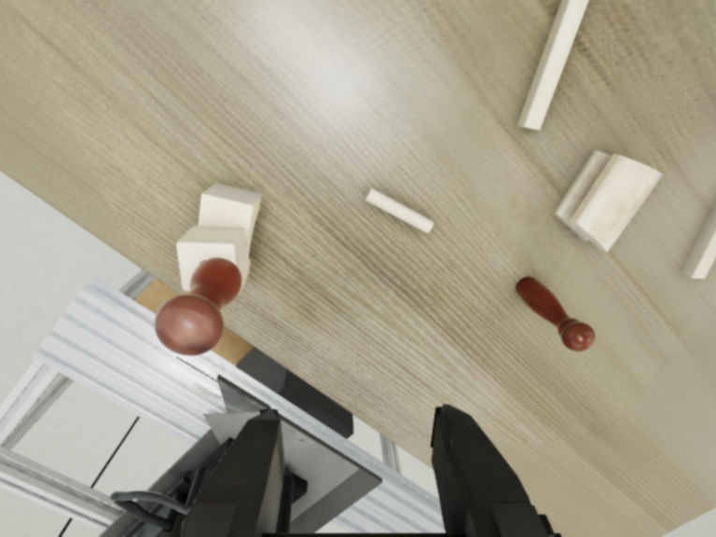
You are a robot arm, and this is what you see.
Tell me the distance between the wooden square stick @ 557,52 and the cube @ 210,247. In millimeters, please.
217 millimeters
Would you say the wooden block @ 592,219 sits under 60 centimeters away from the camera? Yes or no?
yes
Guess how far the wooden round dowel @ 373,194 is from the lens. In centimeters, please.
24.1 centimeters
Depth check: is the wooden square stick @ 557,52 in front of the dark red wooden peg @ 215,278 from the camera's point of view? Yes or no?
no
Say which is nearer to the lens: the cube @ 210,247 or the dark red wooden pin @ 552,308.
the cube
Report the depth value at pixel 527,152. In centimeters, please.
24.5 centimeters
